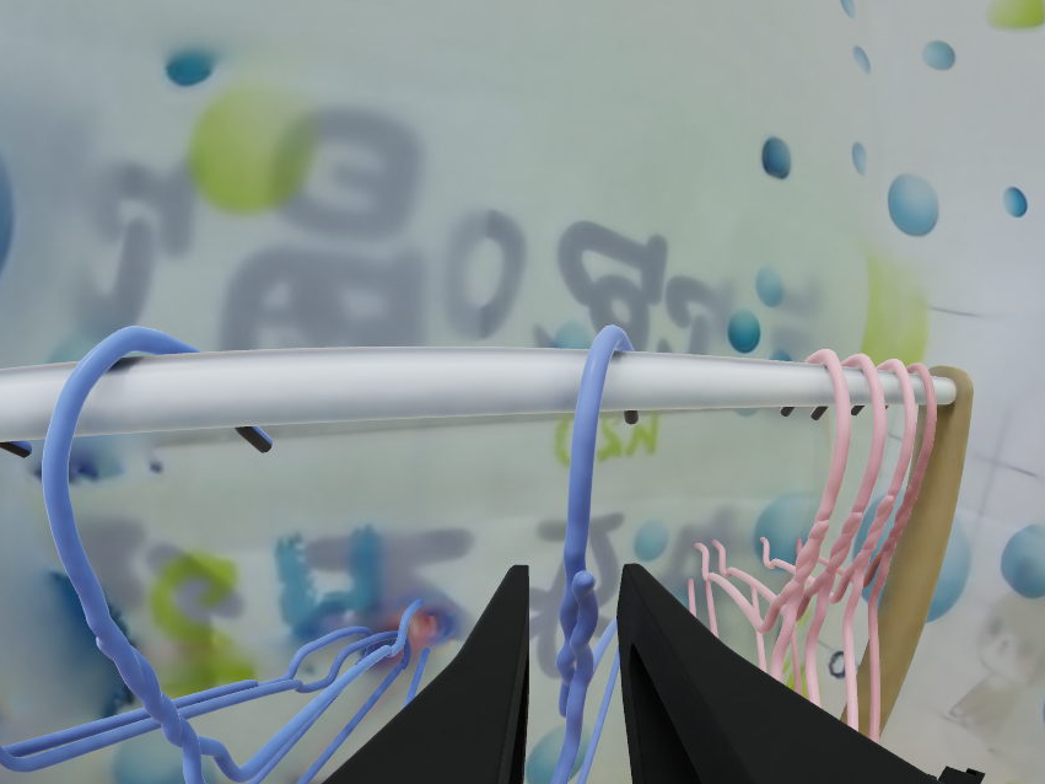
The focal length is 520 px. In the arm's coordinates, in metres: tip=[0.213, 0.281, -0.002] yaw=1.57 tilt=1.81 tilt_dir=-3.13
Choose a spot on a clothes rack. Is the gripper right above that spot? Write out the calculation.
Clothes rack: at (477, 379)
Going straight down, the gripper lands at: (551, 781)
Offset right in the picture ~ -0.019 m
Offset up in the picture ~ 0.001 m
Picture right, in the arm's axes = (cos(yaw), sin(yaw)) = (cos(1.57), sin(1.57)) = (0.001, 1.000)
Picture up, in the arm's axes = (-sin(yaw), cos(yaw)) = (-1.000, 0.001)
Move = offset right * picture right + offset up * picture up = -0.019 * (0.001, 1.000) + 0.001 * (-1.000, 0.001) = (-0.001, -0.019) m
Target = tip + move = (0.213, 0.281) + (-0.001, -0.019) = (0.212, 0.262) m
Distance to move = sqrt((-0.001)**2 + (-0.019)**2) = 0.019 m
Lined up (within 0.02 m)? 0.019 < 0.02, so yes
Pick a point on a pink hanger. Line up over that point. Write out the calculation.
Pink hanger: at (893, 538)
Going straight down, the gripper lands at: (551, 781)
Offset right in the picture ~ 0.140 m
Offset up in the picture ~ 0.072 m
Picture right, in the arm's axes = (cos(yaw), sin(yaw)) = (cos(1.57), sin(1.57)) = (0.001, 1.000)
Picture up, in the arm's axes = (-sin(yaw), cos(yaw)) = (-1.000, 0.001)
Move = offset right * picture right + offset up * picture up = 0.140 * (0.001, 1.000) + 0.072 * (-1.000, 0.001) = (-0.072, 0.140) m
Target = tip + move = (0.213, 0.281) + (-0.072, 0.140) = (0.141, 0.421) m
Distance to move = sqrt((-0.072)**2 + 0.140**2) = 0.157 m
Lined up already (within 0.02 m)? 0.157 >= 0.02, so no
